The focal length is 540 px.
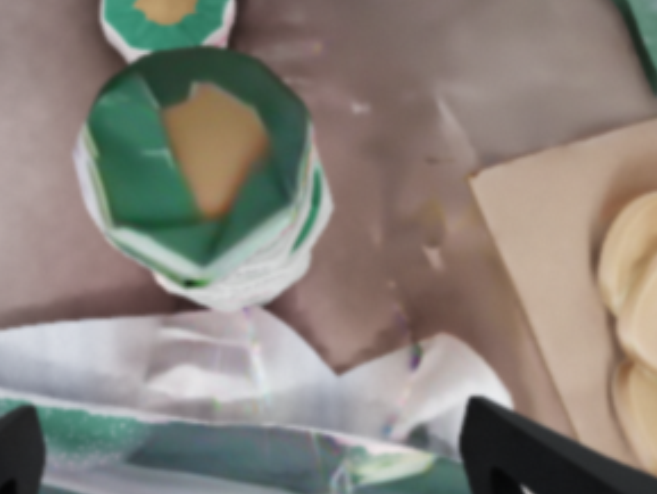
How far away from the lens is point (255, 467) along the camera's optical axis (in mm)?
274

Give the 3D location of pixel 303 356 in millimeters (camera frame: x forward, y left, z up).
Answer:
(314, 19, -67)

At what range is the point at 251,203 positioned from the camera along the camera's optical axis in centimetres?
21.2

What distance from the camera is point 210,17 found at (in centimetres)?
37.6

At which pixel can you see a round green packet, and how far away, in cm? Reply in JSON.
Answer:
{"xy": [205, 146], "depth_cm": 21.8}

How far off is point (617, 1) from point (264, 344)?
0.363 m

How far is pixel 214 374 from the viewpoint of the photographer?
28.9 centimetres

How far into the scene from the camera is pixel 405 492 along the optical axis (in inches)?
11.07

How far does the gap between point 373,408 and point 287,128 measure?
178 millimetres

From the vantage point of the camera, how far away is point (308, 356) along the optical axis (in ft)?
1.036

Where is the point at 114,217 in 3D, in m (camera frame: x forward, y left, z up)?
(0.201, 0.085, 0.010)

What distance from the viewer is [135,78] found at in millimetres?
221

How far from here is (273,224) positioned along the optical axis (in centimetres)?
21.2
